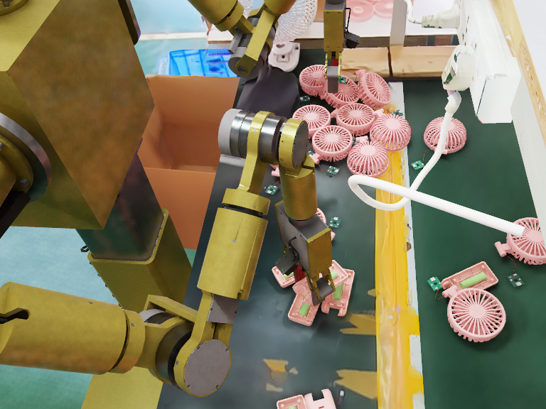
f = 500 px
Order the white cord @ (x=486, y=221) and the white power strip @ (x=485, y=85) by distance to the camera: which is closest?
Between the white cord @ (x=486, y=221) and the white power strip @ (x=485, y=85), the one that comes first in depth is the white cord.

Is the camera more than 45 centimetres away from pixel (x=124, y=74)?
yes

depth of pixel (x=205, y=380)
Give it in centimeters.
Pixel (x=205, y=380) appears at a camera distance of 62.0 centimetres.

Give me the range from the camera to pixel (x=114, y=257). Give it in centimeters.
The camera is separated from pixel (x=114, y=257) by 99.8 centimetres.

Estimate how far from the lens pixel (x=190, y=66) is. Give it in centimeters.
The distance between the camera and pixel (x=190, y=66) comes out to 239.9 centimetres.

